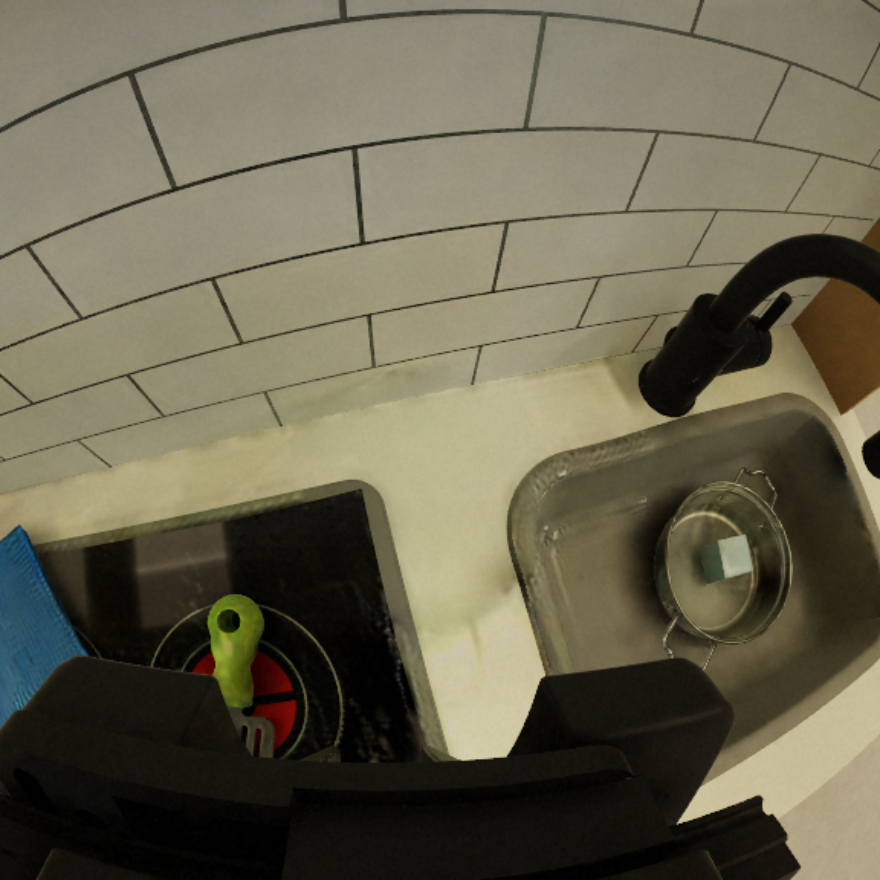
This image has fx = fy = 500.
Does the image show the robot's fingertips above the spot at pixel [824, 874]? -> yes
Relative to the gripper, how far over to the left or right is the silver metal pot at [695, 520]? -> right 0.206m
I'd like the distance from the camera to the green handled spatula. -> ~0.180m
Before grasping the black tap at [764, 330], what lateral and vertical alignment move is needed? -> right 0.199m, up 0.135m
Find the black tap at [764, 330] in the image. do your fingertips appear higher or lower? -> lower
